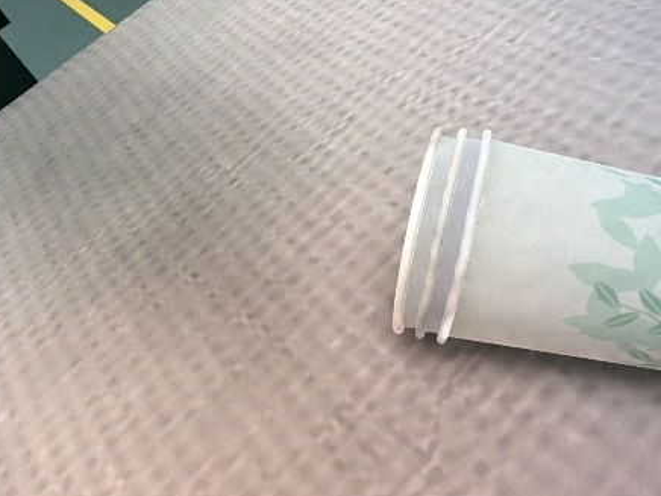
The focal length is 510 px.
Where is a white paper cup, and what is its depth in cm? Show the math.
Position in the image: (516, 264)
Endpoints: (549, 351), (572, 157)
Apparent size = sqrt((572 - 549)^2 + (351 - 157)^2) = 195 px
True size ≈ 5.7 cm
Distance = focal length * true size / apparent size = 510 * 5.7 / 195 = 14.9 cm
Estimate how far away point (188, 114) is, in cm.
31.0
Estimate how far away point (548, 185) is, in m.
0.14
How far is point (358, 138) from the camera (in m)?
0.26
